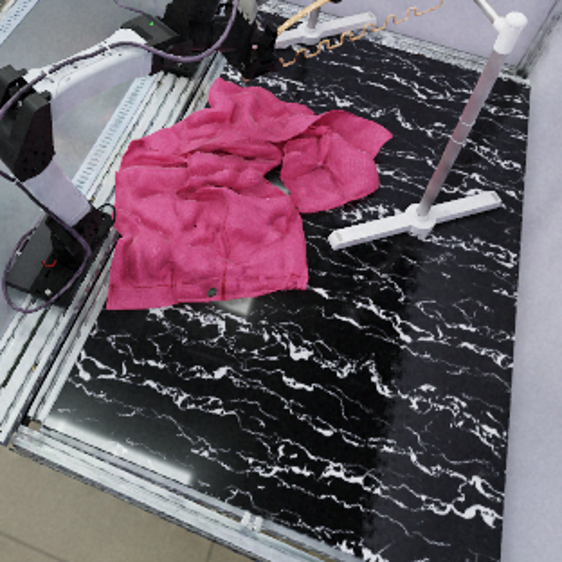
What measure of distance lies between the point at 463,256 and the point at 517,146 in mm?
341

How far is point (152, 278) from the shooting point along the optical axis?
118.1cm

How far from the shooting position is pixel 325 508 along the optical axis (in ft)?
3.56

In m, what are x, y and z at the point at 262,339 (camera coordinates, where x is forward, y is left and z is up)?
(1.187, 0.039, -0.091)

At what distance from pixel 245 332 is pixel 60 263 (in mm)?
351

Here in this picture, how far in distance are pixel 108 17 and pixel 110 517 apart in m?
1.25

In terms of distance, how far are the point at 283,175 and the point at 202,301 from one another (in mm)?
330

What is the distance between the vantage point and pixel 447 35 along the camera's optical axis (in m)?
1.63

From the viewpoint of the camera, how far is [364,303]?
125.2 centimetres

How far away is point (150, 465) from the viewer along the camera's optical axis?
106.6 cm

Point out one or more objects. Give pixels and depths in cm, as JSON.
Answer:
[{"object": "pink trousers", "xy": [173, 236], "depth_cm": 122.7}]

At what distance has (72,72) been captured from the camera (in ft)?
2.63

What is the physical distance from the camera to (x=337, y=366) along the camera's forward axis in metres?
1.19

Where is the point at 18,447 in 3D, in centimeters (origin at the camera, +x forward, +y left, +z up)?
(109.0, 42.7, -25.9)

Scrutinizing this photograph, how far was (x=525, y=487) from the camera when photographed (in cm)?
109.4
